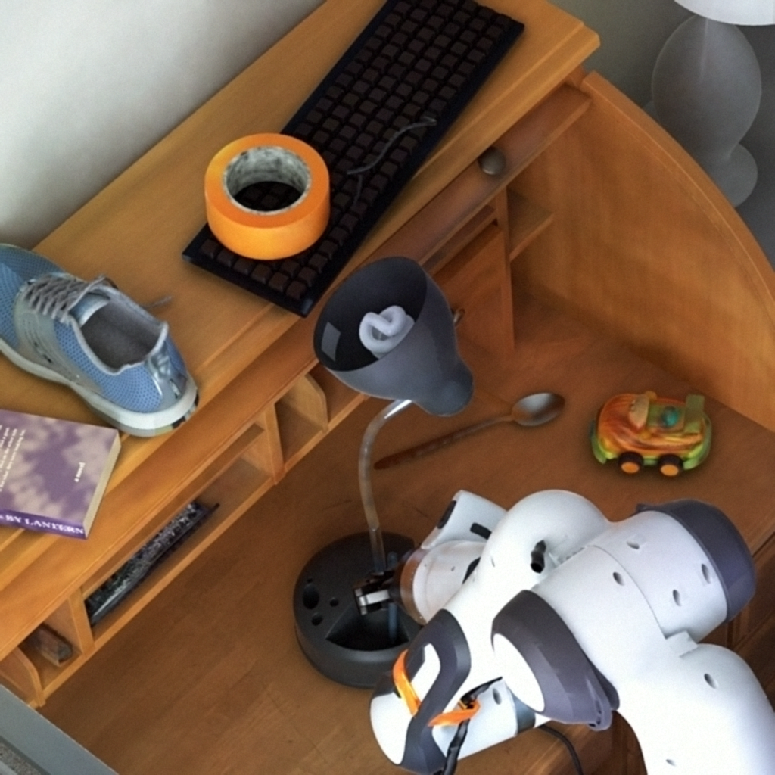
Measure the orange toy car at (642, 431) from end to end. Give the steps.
True size ≈ 13.1 cm
Edges: (590, 428), (711, 437)
Size in the image = √((711 - 590)² + (437 - 428)²) = 121 px
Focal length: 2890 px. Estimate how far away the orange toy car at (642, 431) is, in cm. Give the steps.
Depth = focal length · true size / size in the image = 2890 · 13.1 / 121 = 312.9 cm
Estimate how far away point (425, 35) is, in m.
2.917
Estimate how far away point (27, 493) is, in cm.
259.1
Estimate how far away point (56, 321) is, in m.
2.627
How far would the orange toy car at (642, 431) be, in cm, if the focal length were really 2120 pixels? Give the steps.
Depth = focal length · true size / size in the image = 2120 · 13.1 / 121 = 229.5 cm
